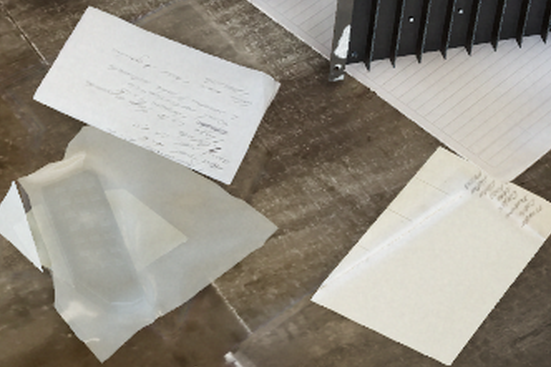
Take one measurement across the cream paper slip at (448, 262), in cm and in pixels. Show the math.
Actual size ≈ 9.9 cm
Endpoints: (383, 213), (497, 300)
Size in pixels = sqrt((497 - 383)^2 + (300 - 213)^2) = 143 px
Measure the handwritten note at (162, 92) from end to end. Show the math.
Actual size ≈ 14.6 cm
Endpoints: (62, 49), (254, 132)
Size in pixels = sqrt((254 - 62)^2 + (132 - 49)^2) = 209 px
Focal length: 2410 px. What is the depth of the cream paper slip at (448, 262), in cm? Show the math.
Distance = focal length * actual size / size in pixels = 2410 * 9.9 / 143 = 166.8 cm
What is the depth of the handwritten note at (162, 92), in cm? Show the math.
Distance = focal length * actual size / size in pixels = 2410 * 14.6 / 209 = 168.4 cm
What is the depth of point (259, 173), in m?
1.643
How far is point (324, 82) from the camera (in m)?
1.699
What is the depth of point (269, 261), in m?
1.591
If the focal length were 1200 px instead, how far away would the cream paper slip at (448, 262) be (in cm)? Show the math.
Distance = focal length * actual size / size in pixels = 1200 * 9.9 / 143 = 83.1 cm
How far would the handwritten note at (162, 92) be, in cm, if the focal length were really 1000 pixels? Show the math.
Distance = focal length * actual size / size in pixels = 1000 * 14.6 / 209 = 69.9 cm
